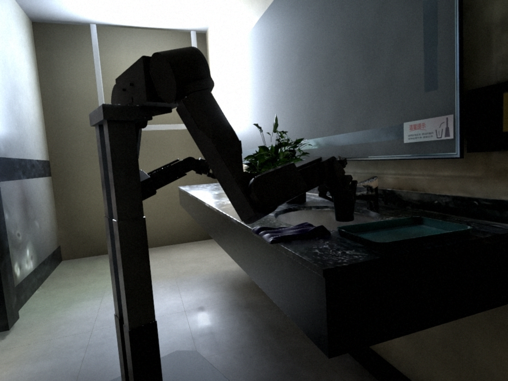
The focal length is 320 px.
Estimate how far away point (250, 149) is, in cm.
266.8
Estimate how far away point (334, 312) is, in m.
0.638
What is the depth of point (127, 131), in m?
0.851
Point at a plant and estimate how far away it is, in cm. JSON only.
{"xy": [270, 157], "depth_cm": 160.3}
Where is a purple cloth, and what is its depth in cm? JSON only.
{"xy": [309, 230], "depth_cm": 86.9}
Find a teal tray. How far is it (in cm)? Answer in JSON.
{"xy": [418, 227], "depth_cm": 87.7}
